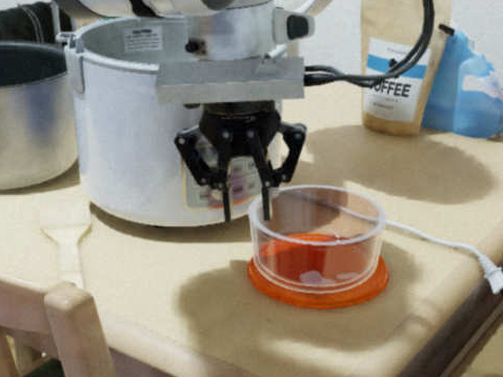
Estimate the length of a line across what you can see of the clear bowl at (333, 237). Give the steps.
Physical size ≈ 13.9 cm
Edge pixels: (251, 239), (381, 239)
Apparent size = 381 - 251 = 130 px
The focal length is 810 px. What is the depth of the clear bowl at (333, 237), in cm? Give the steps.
Distance from the camera = focal length × physical size / apparent size = 810 × 13.9 / 130 = 86.6 cm
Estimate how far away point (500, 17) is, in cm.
138.3
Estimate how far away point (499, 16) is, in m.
1.383
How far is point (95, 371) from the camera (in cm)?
71.4
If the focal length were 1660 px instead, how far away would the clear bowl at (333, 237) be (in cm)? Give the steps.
Distance from the camera = focal length × physical size / apparent size = 1660 × 13.9 / 130 = 177.5 cm
